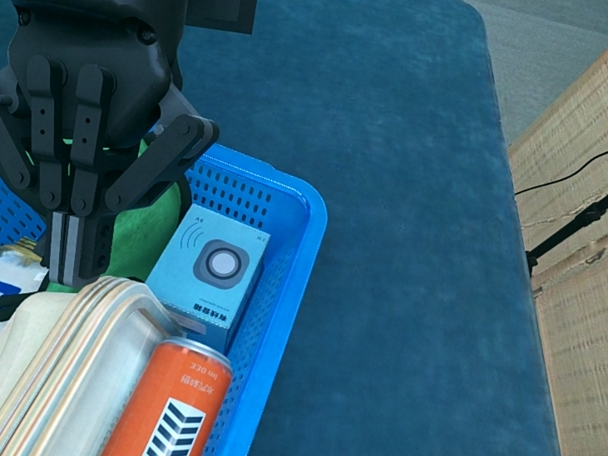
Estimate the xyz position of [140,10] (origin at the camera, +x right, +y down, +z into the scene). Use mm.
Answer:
(-67, -89, 179)

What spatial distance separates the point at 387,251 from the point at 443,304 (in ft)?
0.26

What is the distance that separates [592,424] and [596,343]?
193mm

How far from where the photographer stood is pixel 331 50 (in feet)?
2.02

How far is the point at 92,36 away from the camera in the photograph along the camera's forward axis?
0.19 meters

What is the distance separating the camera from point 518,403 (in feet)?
1.36

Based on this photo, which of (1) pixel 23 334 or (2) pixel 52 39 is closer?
(2) pixel 52 39

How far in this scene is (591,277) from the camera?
3.771ft

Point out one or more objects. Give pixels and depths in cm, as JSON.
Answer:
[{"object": "orange drink can", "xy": [182, 369], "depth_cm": 27.4}]

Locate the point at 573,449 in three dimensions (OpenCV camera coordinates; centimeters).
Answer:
(66.9, 55.1, 109.2)

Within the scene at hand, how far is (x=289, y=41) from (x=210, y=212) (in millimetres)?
356

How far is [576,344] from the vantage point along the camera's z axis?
1149 millimetres

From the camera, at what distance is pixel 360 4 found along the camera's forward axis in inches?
27.07

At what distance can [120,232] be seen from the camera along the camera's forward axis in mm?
326

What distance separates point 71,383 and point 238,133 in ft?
1.13

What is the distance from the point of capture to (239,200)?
46.3 centimetres

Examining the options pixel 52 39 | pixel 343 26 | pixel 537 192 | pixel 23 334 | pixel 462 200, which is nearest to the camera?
pixel 52 39

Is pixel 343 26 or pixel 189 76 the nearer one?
pixel 189 76
